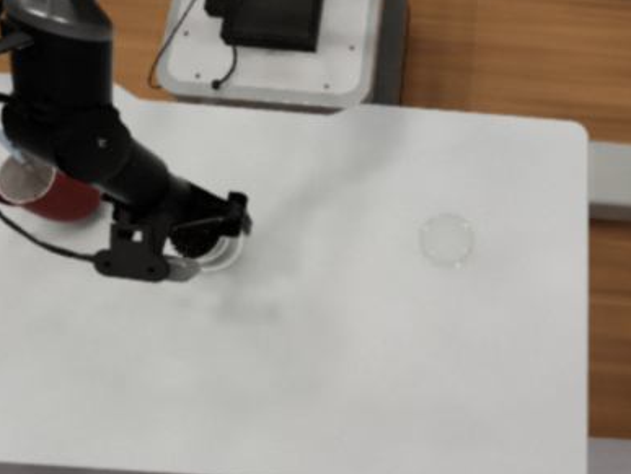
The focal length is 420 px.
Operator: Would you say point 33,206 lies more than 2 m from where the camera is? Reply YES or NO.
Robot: NO
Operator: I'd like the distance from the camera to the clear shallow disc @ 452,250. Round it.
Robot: approx. 0.62 m
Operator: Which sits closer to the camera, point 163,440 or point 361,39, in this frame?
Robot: point 163,440
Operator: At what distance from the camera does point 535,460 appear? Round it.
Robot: approx. 0.51 m
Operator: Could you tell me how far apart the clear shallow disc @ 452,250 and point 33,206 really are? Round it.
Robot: approx. 0.59 m
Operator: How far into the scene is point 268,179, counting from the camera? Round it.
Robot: approx. 0.74 m
